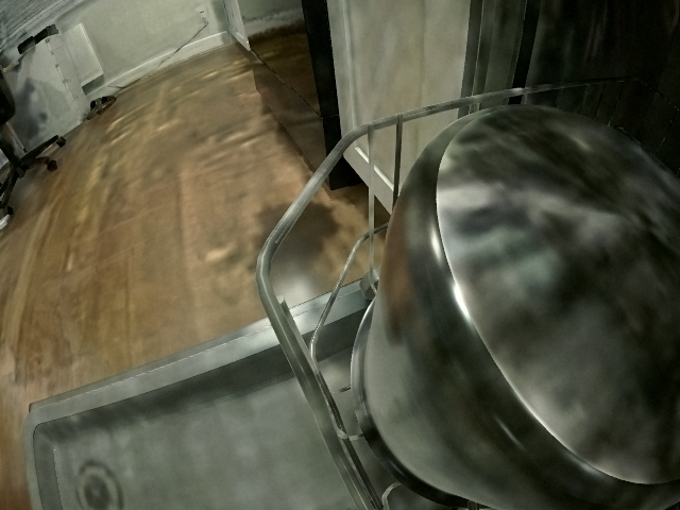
Where along the depth axis is the surface at (x=24, y=346), counting from the camera? Answer: That's 51.9 centimetres.
Does the camera see the dishwasher rack at (x=283, y=320) at a greater distance than the surface at (x=115, y=359)? Answer: Nope
Depth-wise, which is further back, the surface at (x=302, y=170) or the surface at (x=602, y=103)? Answer: That would be the surface at (x=302, y=170).
How far into the scene is the surface at (x=482, y=330), counting from the camera? Answer: Maybe 6.8 centimetres.
In this picture, how far from the camera is the surface at (x=108, y=341)? Answer: Its depth is about 52.9 centimetres.
So how far away from us is the surface at (x=162, y=437) in this picture? Answer: I'd estimate 25.3 centimetres.
How far do you reckon the surface at (x=162, y=437) is from the surface at (x=602, y=103)? Answer: The distance is about 65.9 centimetres.
